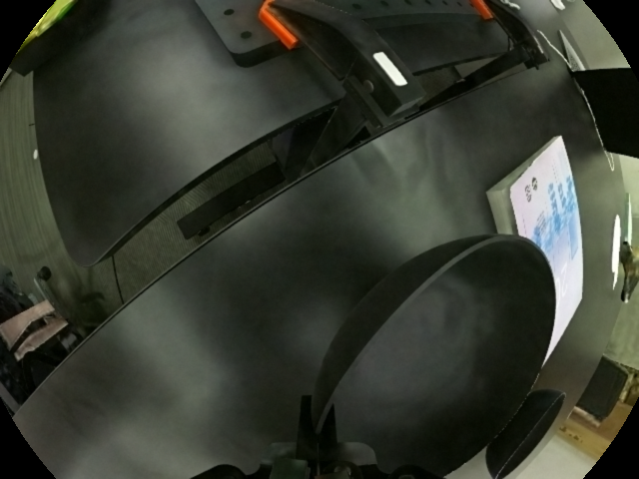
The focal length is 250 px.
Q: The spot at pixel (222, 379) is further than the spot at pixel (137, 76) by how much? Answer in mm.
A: The spot at pixel (222, 379) is farther by 44 mm.
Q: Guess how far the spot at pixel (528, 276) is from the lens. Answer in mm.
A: I'd say 115 mm.
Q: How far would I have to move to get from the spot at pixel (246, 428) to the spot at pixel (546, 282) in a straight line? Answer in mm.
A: Around 234 mm.
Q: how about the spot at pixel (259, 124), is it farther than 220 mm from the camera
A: no
